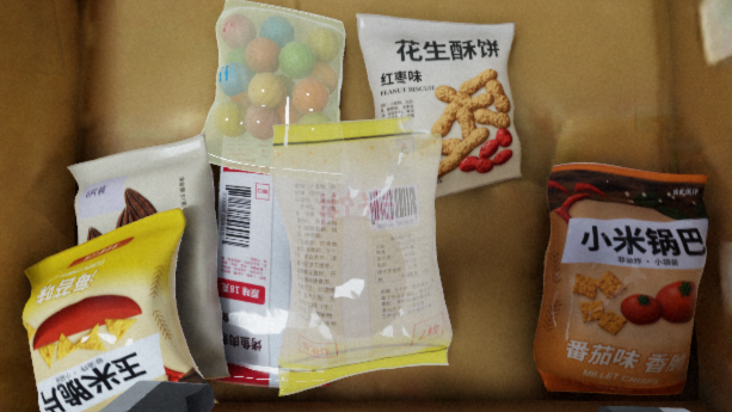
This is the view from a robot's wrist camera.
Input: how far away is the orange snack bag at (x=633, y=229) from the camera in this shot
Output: 18.9 cm
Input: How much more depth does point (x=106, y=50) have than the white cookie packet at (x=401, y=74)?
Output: 3.8 cm
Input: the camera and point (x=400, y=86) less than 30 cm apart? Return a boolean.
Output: true
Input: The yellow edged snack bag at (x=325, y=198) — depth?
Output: 19.0 cm
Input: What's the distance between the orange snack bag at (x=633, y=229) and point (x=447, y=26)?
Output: 13.3 cm
